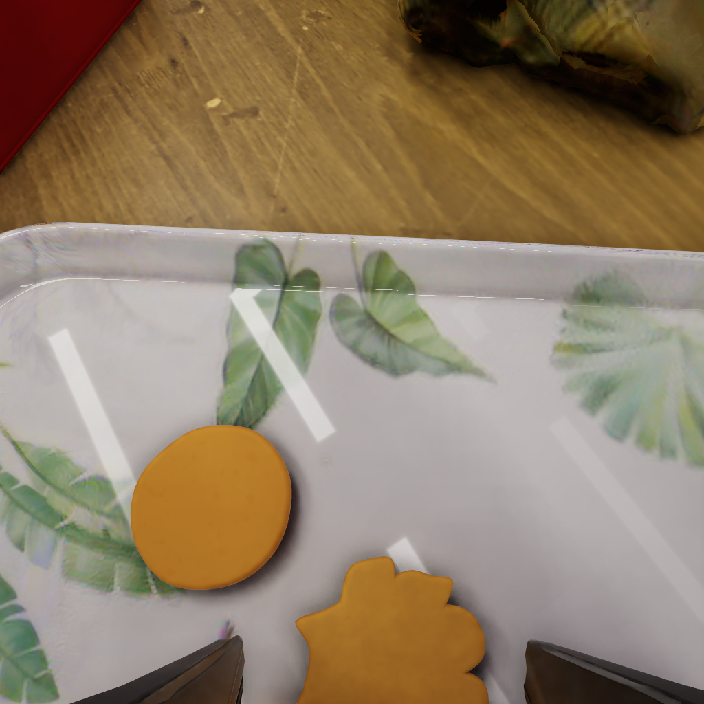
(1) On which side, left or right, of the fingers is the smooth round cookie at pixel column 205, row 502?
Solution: To reach the smooth round cookie at pixel column 205, row 502, the hand has to go left.
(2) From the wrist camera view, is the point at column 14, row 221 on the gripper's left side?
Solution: Yes
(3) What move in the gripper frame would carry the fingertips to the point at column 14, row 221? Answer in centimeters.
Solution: The fingertips will meet the point at column 14, row 221 after a gripper-frame move of 13.6 centimeters to the left, 7.2 centimeters up and 11.5 centimeters forward.
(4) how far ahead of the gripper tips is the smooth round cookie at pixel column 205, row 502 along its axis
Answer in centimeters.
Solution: Looking down the gripper's axis, the fingertips are behind the smooth round cookie at pixel column 205, row 502 by 3.5 centimeters.
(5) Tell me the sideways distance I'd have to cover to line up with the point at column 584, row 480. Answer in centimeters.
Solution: The lateral move that lines the hand up with the point at column 584, row 480 is 6.0 centimeters to the right.
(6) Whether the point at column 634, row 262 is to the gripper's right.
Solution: Yes
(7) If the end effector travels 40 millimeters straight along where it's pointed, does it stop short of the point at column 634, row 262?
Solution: Yes
